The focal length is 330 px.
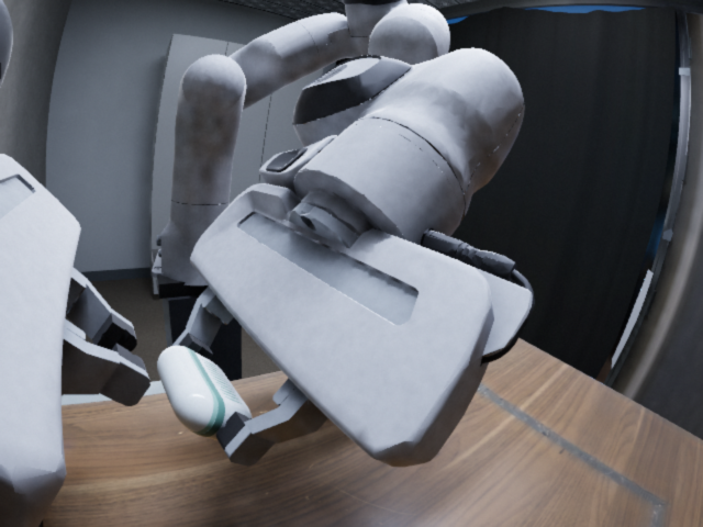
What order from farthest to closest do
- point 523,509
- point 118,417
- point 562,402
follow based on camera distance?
point 562,402, point 118,417, point 523,509

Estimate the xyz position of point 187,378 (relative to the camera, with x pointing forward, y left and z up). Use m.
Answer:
(0.129, 0.074, -0.052)

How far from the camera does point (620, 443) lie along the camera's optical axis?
29.0cm

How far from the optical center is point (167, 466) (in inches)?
8.63

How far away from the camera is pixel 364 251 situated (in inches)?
5.50

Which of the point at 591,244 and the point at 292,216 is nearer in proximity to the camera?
the point at 292,216

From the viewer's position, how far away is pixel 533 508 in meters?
0.218

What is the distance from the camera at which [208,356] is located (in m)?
0.177

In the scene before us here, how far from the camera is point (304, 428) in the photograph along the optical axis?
12.2 centimetres

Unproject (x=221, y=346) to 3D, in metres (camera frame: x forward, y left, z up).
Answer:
(0.597, 0.254, -0.162)

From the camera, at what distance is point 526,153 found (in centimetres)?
153.5

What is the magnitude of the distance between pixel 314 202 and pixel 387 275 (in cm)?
5.4

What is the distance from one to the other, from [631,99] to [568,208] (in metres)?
0.663

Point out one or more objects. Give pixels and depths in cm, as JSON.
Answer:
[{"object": "white case", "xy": [197, 385], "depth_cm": 12.7}]

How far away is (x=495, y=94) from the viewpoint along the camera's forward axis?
16.8cm

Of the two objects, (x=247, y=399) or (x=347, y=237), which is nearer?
(x=347, y=237)

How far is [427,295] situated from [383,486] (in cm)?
23.2

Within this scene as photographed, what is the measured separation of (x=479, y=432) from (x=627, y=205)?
1.459 metres
